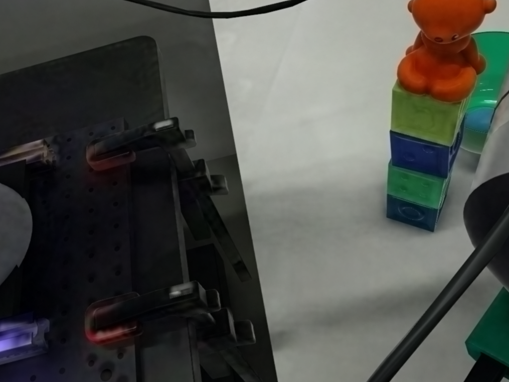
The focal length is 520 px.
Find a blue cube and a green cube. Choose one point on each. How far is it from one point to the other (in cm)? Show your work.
Blue cube: pixel (407, 156), depth ≈ 48.6 cm
Green cube: pixel (431, 193), depth ≈ 51.8 cm
Gap in the image plane ≈ 4.7 cm
Depth gap = 51.8 - 48.6 = 3.2 cm
Straight-line distance = sqrt(gap in the image plane^2 + depth gap^2) = sqrt(4.7^2 + 3.2^2) = 5.7 cm
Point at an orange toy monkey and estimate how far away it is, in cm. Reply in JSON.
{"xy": [435, 56], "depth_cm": 39.1}
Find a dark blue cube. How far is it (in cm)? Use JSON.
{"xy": [403, 210], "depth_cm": 57.0}
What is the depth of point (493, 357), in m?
0.262
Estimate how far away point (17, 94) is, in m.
0.657
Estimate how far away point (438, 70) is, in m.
0.393
